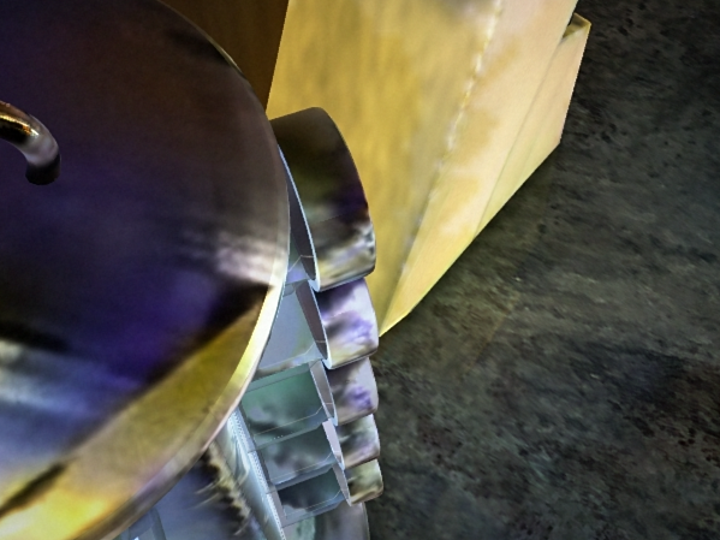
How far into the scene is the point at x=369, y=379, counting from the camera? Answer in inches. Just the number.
13.6
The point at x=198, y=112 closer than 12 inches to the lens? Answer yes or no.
Yes.
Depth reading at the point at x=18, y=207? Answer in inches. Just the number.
8.4
